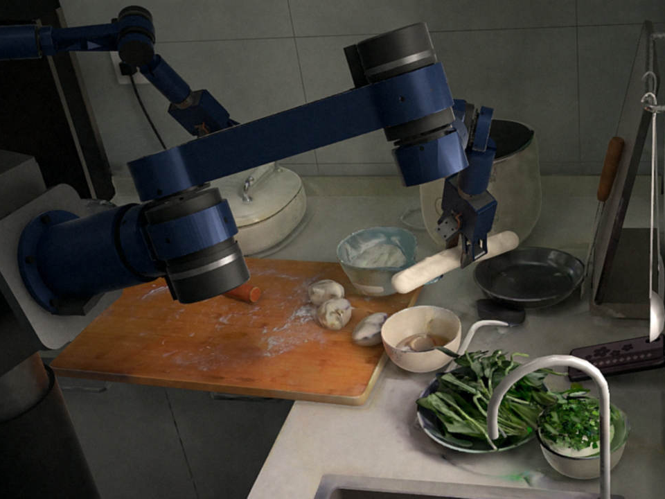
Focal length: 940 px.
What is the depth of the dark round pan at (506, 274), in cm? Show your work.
Actual size ≈ 20.5 cm
Edge pixels: (473, 277), (583, 277)
Size in pixels = 583 - 473 = 110 px
Distance = focal length × actual size / size in pixels = 940 × 20.5 / 110 = 175.2 cm
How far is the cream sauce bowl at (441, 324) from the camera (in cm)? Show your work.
Actual size ≈ 13.1 cm
Edge pixels: (381, 338), (460, 338)
Size in pixels = 460 - 381 = 79 px
Distance = focal length × actual size / size in pixels = 940 × 13.1 / 79 = 155.9 cm
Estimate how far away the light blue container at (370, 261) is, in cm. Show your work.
Actual size ≈ 14.3 cm
Edge pixels: (338, 261), (416, 261)
Size in pixels = 416 - 338 = 78 px
Distance = focal length × actual size / size in pixels = 940 × 14.3 / 78 = 172.3 cm
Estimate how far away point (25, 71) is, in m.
2.09
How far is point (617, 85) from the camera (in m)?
1.93
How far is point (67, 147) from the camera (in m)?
2.17
